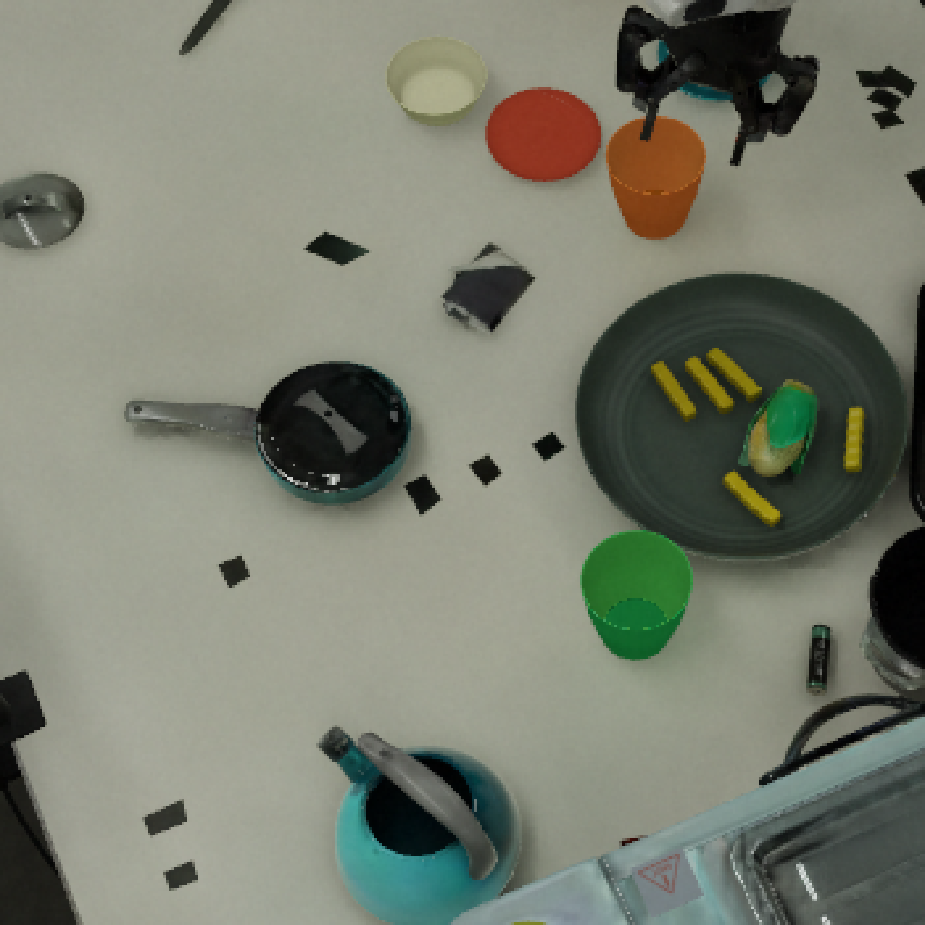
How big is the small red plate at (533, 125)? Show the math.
Real size ≈ 9.5 cm
Opposite edges: (485, 134), (600, 134)
Size in pixels = 600 - 485 = 115 px
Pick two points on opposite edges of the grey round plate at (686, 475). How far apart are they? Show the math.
Real size ≈ 25.2 cm
Opposite edges: (575, 417), (908, 417)
Size in pixels = 908 - 575 = 333 px
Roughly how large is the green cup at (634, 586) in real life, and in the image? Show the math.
Real size ≈ 8.7 cm
Opposite edges: (605, 645), (660, 535)
Size in pixels = sqrt((660 - 605)^2 + (645 - 535)^2) = 123 px
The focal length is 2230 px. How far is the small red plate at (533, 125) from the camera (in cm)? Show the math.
Depth = focal length * real size / size in pixels = 2230 * 9.5 / 115 = 184.2 cm
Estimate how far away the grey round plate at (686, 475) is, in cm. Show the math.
Depth = focal length * real size / size in pixels = 2230 * 25.2 / 333 = 168.8 cm
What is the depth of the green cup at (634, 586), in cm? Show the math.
Depth = focal length * real size / size in pixels = 2230 * 8.7 / 123 = 157.7 cm
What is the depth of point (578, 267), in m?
1.779
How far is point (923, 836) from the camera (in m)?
1.335
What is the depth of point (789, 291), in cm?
174.2
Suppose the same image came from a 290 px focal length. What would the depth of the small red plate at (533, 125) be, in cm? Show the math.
Depth = focal length * real size / size in pixels = 290 * 9.5 / 115 = 24.0 cm
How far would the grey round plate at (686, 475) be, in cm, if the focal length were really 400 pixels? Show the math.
Depth = focal length * real size / size in pixels = 400 * 25.2 / 333 = 30.3 cm
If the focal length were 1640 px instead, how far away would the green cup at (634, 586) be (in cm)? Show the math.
Depth = focal length * real size / size in pixels = 1640 * 8.7 / 123 = 116.0 cm
